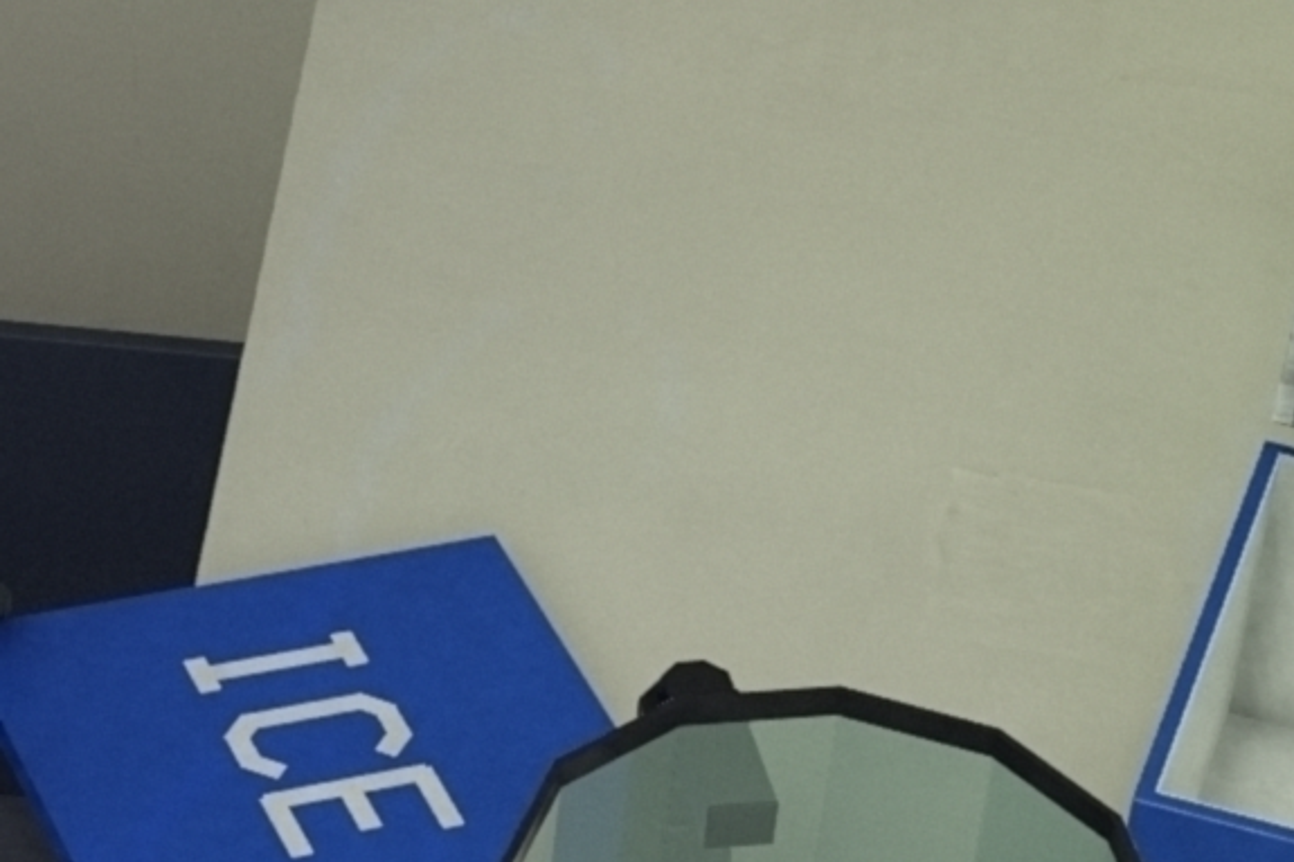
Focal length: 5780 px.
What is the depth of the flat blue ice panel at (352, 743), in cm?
113.4
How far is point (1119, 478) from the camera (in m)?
1.20
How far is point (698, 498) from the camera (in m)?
1.18
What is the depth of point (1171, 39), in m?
1.34
